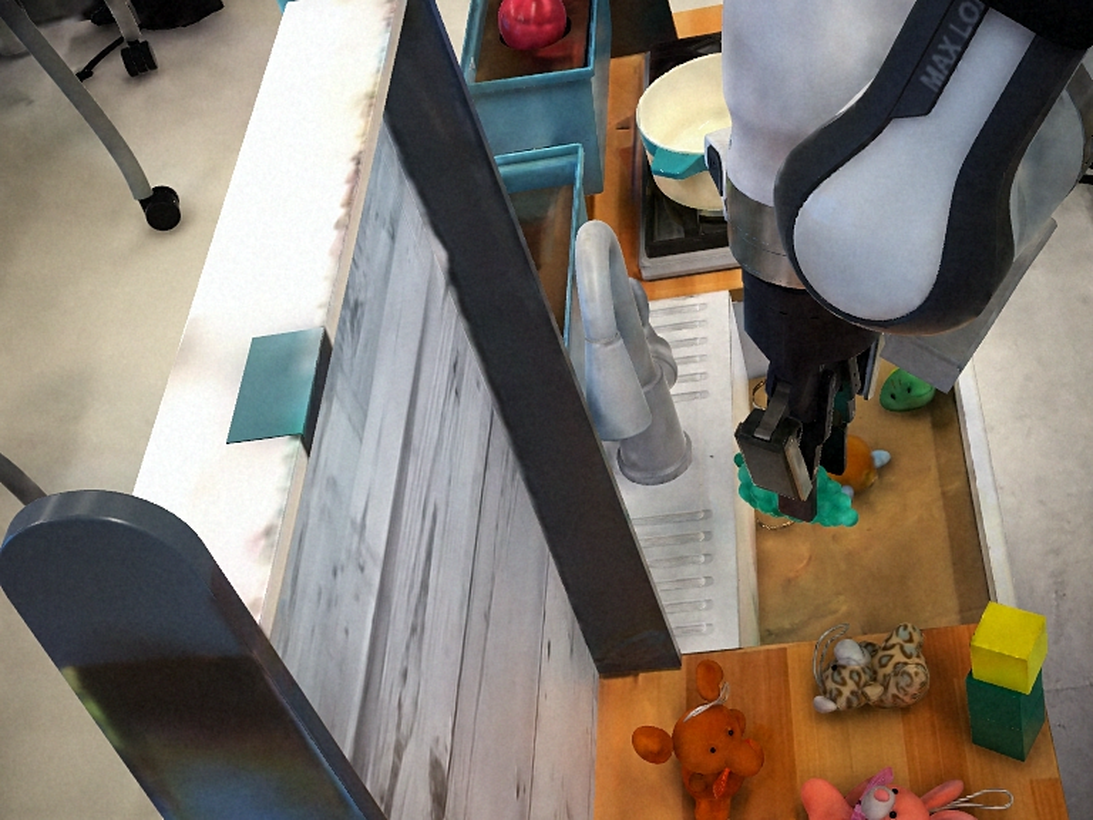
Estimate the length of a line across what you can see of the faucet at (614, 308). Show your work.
Actual span ≈ 12.4 cm
Opposite edges: (607, 223), (625, 439)
Span in the image = √((625 - 607)² + (439 - 223)²) = 217 px
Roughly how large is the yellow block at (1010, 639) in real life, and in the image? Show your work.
Actual span ≈ 4.0 cm
Opposite edges: (997, 684), (1019, 609)
Span in the image = √((1019 - 997)² + (684 - 609)²) = 78 px
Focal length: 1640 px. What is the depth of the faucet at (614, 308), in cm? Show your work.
Depth = focal length × actual span / span in the image = 1640 × 12.4 / 217 = 93.7 cm
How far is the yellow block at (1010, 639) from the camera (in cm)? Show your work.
Depth = focal length × actual span / span in the image = 1640 × 4.0 / 78 = 84.1 cm
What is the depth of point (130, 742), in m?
0.440
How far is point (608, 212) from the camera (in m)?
1.289
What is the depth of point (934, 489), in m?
1.118
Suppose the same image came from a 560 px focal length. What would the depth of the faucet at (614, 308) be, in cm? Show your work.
Depth = focal length × actual span / span in the image = 560 × 12.4 / 217 = 32.0 cm
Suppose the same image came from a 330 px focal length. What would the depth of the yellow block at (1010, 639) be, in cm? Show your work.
Depth = focal length × actual span / span in the image = 330 × 4.0 / 78 = 16.9 cm
